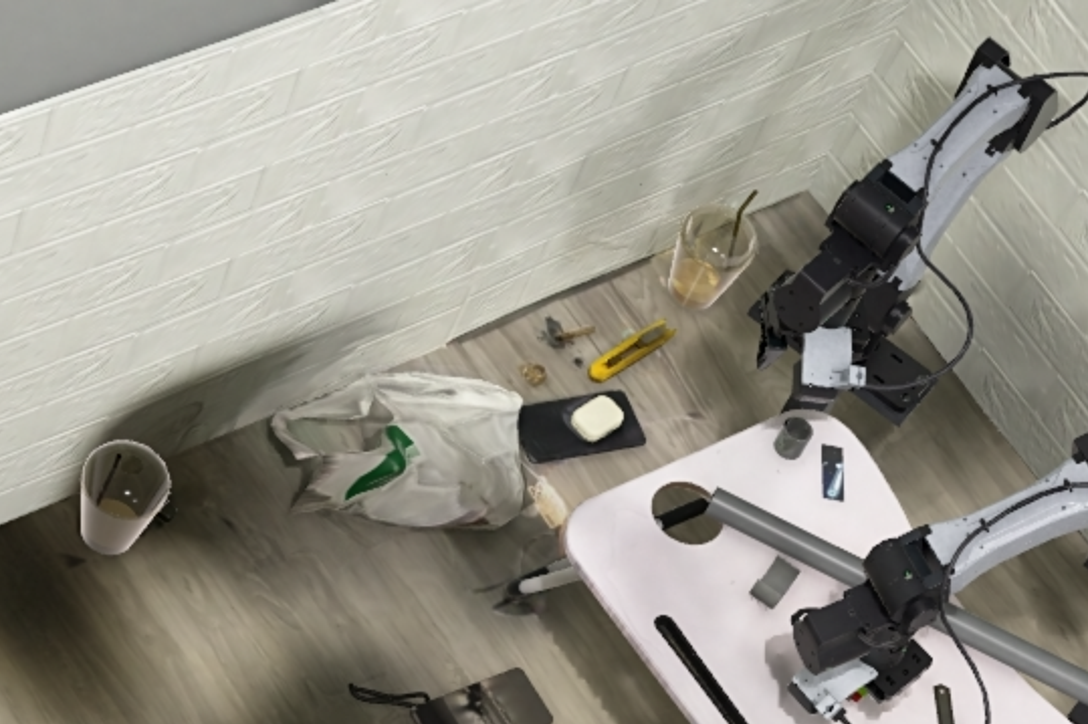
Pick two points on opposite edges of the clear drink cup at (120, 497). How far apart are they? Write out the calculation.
True size ≈ 9.4 cm
Edge pixels: (81, 497), (169, 497)
Size in pixels = 169 - 81 = 88 px
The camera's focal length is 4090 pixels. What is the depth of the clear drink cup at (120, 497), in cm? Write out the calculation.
Depth = focal length * true size / size in pixels = 4090 * 9.4 / 88 = 436.9 cm
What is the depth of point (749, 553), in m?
4.340
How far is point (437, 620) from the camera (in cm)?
449.6
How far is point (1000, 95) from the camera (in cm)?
417.6
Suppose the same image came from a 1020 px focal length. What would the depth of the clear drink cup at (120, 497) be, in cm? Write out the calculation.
Depth = focal length * true size / size in pixels = 1020 * 9.4 / 88 = 109.0 cm
